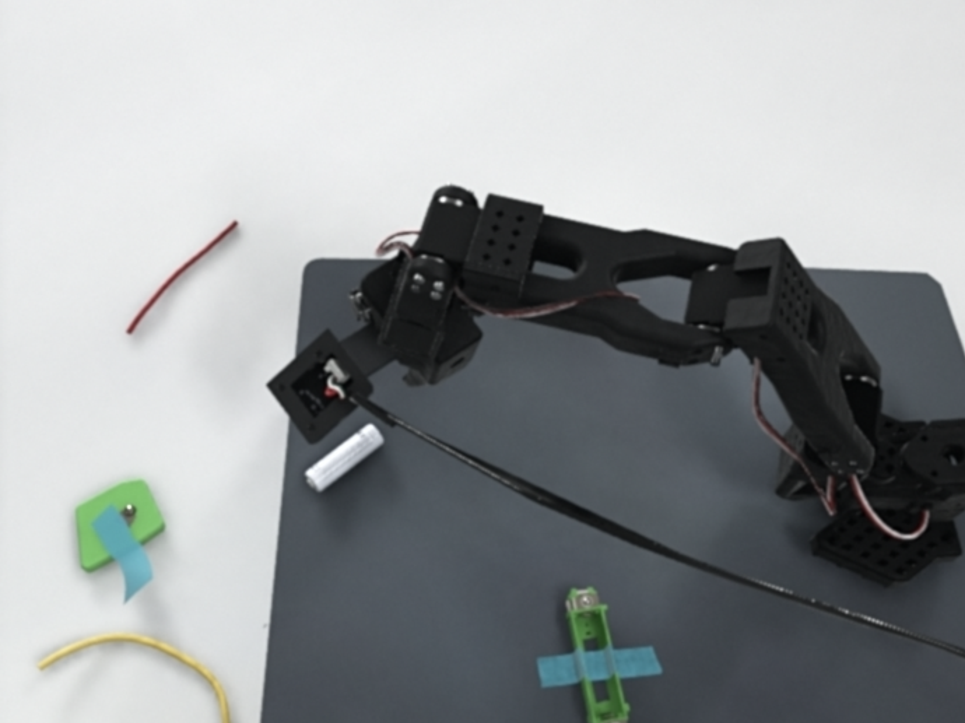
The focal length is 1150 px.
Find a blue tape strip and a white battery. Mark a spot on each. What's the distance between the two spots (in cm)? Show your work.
Blue tape strip: pixel (621, 664), depth ~ 66.1 cm
White battery: pixel (327, 473), depth ~ 69.0 cm
Offset across the image ~ 20.3 cm
Depth offset = 69.0 - 66.1 = 2.9 cm
Distance = sqrt(offset across the image**2 + depth offset**2) = sqrt(20.3**2 + 2.9**2) = 20.5 cm
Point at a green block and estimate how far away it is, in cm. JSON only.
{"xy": [105, 518], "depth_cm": 67.3}
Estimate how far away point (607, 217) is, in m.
0.814
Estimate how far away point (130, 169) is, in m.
0.802
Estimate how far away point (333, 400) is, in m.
0.619
